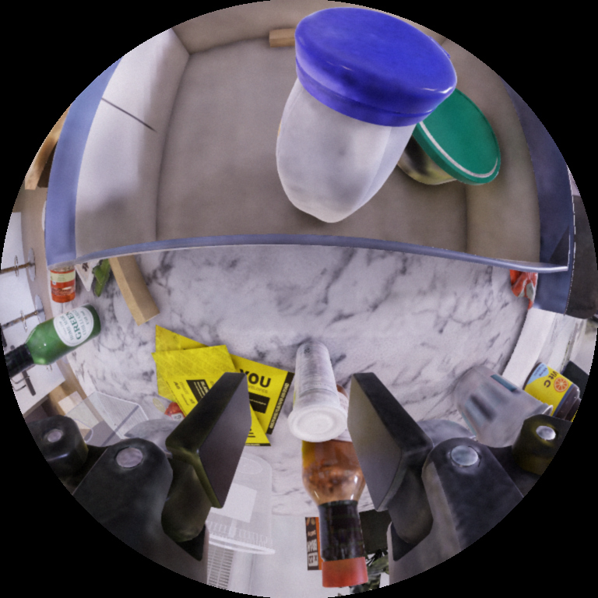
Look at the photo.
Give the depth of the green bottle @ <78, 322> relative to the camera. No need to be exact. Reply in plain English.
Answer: The distance from the camera to the green bottle @ <78, 322> comes out to 14 centimetres.
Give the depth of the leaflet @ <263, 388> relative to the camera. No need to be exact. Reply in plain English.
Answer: The distance from the camera to the leaflet @ <263, 388> comes out to 19 centimetres.
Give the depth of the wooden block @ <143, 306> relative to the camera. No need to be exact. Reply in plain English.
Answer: The distance from the camera to the wooden block @ <143, 306> comes out to 16 centimetres.
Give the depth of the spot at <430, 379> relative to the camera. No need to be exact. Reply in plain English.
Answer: The distance from the camera to the spot at <430, 379> comes out to 19 centimetres.
